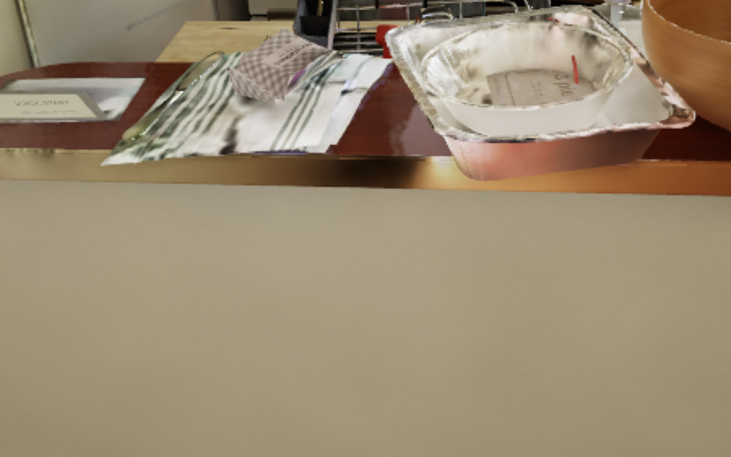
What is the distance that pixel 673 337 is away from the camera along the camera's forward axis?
43.69 inches

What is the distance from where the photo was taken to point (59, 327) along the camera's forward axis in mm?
1226

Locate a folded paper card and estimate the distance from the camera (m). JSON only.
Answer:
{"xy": [33, 104], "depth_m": 1.107}

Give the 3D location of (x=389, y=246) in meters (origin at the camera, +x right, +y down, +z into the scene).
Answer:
(0.028, 0.021, 1.085)

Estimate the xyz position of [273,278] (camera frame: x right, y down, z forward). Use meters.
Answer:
(-0.113, 0.062, 1.134)

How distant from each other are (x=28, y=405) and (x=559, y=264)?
0.777m

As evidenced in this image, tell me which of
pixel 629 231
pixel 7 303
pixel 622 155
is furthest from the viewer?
pixel 7 303

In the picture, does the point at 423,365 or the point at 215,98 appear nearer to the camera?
the point at 215,98

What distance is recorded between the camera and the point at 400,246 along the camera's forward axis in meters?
1.083

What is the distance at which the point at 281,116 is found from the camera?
1038 mm

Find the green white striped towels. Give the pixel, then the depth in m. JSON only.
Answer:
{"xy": [325, 104], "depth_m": 1.051}

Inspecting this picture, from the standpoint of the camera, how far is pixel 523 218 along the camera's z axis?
1.040m

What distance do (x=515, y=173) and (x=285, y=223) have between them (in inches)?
12.15

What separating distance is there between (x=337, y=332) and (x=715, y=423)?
0.495 m

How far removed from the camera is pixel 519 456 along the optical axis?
1.255m

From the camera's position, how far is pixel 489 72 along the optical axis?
109.1cm

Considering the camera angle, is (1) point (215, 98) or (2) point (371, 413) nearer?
(1) point (215, 98)

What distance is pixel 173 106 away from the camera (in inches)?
42.47

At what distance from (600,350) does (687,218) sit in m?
0.212
